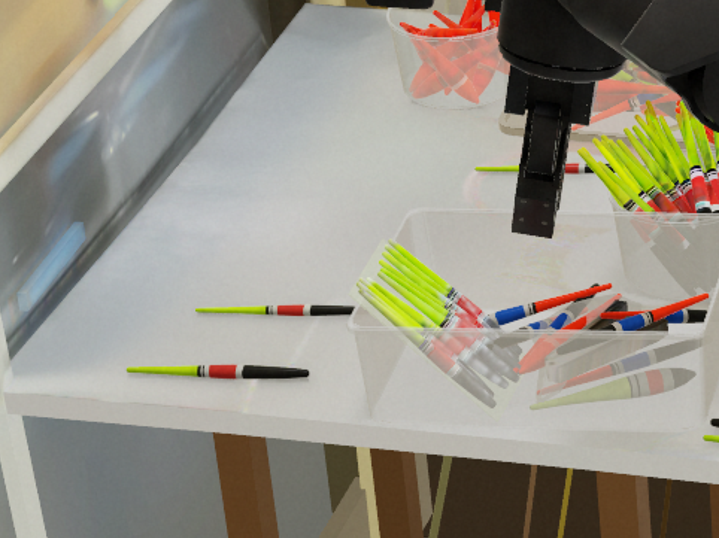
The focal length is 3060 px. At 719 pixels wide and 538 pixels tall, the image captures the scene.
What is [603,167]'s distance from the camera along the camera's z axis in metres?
2.06

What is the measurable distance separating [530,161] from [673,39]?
1.189 ft

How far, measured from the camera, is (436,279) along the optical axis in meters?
2.00

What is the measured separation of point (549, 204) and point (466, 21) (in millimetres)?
459

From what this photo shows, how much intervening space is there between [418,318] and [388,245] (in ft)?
0.21

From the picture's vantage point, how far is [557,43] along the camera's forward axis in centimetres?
176.2

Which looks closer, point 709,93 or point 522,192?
point 709,93

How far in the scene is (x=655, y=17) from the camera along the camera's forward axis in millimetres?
1573

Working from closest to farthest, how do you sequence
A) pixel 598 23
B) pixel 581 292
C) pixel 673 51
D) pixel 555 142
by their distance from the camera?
pixel 673 51 < pixel 598 23 < pixel 555 142 < pixel 581 292

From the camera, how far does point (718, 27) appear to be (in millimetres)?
1538

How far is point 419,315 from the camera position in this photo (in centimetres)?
196.4

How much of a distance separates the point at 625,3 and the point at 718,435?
0.36m

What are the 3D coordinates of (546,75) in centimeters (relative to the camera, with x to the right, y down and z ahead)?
(10.8, -11.2, 177.3)

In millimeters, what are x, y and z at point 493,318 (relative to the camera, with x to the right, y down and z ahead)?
(89, 33, 2036)

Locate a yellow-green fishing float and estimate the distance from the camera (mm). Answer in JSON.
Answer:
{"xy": [622, 197], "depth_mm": 2048}

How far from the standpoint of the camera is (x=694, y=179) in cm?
207.4

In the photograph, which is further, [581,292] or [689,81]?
[581,292]

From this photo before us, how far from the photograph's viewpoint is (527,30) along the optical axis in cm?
176.7
